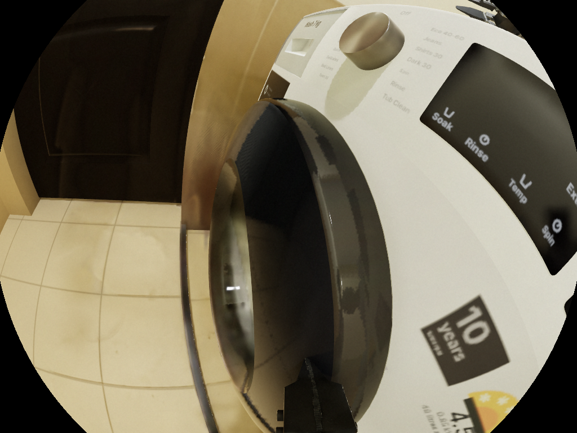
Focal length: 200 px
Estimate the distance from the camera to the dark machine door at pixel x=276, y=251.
Approx. 12.5 centimeters.

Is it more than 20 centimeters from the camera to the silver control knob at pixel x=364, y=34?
No.

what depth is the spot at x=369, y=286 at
Approx. 9.0 centimeters.

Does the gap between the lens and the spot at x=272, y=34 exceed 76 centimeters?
No.

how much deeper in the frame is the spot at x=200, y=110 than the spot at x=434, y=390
Approx. 40.5 centimeters.

